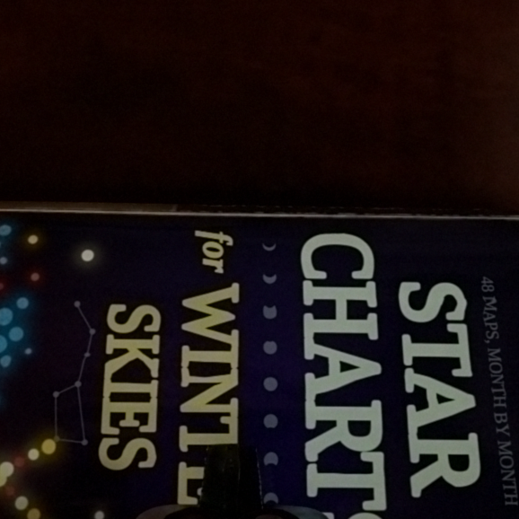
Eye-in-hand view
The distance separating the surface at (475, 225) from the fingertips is 12 cm.
